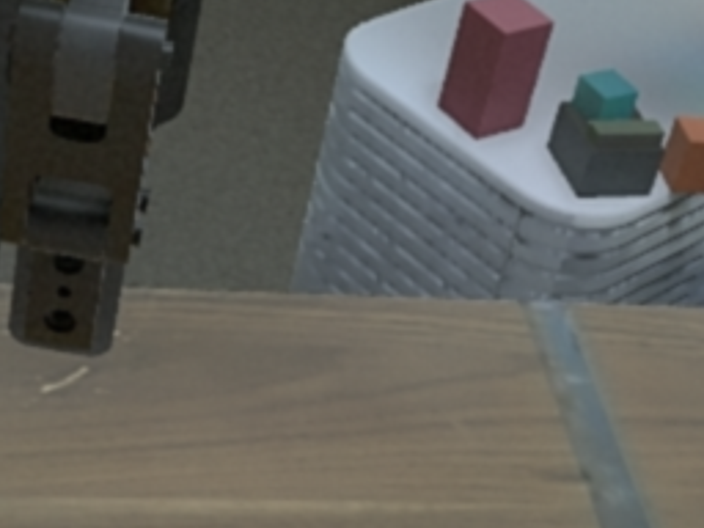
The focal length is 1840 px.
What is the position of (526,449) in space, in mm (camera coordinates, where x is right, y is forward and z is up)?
(61, 665, -66)

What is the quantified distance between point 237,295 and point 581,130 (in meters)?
0.61

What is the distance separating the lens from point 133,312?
0.68 meters

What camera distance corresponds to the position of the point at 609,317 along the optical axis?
28.87 inches

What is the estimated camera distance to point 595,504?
65.0 cm

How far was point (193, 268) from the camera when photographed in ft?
6.85

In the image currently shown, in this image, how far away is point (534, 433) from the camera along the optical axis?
2.206 feet

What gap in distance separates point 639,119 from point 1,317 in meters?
0.71

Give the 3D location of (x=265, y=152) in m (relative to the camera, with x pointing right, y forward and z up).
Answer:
(-0.108, 2.289, 0.139)

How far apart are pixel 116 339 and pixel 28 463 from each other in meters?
0.07

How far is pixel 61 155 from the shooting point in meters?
0.31

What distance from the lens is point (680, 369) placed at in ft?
2.35

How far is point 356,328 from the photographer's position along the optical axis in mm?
698

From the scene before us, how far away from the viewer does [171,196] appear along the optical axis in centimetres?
218.3

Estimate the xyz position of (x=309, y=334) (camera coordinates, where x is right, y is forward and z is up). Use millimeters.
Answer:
(-16, 690, -26)
